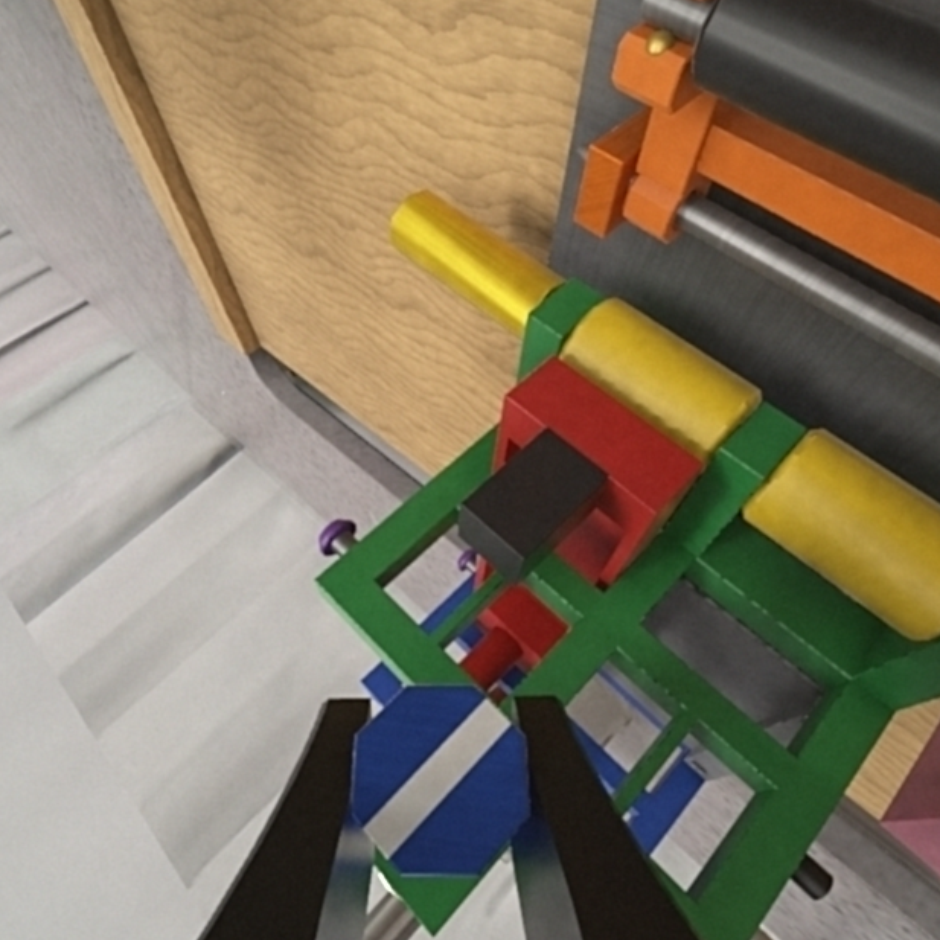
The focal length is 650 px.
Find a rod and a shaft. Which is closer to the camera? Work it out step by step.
Rod: pixel (771, 261), depth ≈ 11.1 cm
Shaft: pixel (495, 268), depth ≈ 14.9 cm
Depths: 11.1 < 14.9
Closer: rod
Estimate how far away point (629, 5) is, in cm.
11.6
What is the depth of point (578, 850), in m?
0.067
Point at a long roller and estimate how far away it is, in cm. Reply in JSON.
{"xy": [832, 84], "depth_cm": 7.2}
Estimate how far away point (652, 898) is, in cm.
6.2
